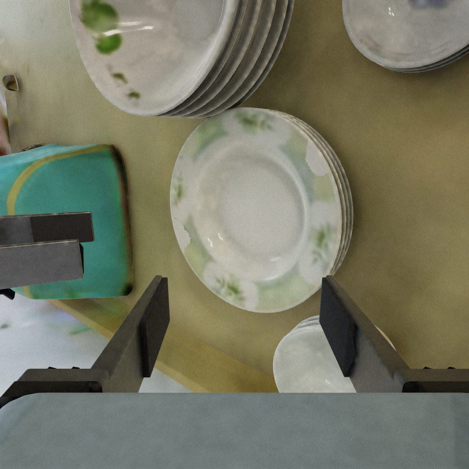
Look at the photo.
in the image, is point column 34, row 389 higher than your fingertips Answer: no
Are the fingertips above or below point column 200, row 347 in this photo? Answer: above
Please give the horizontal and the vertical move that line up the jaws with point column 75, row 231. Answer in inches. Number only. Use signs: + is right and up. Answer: -6.2, 0.1
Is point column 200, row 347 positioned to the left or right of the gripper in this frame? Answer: left
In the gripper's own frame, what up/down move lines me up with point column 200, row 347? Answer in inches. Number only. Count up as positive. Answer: -8.5
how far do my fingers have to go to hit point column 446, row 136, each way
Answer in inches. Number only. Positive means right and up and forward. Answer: 6.5, 3.6, 4.2
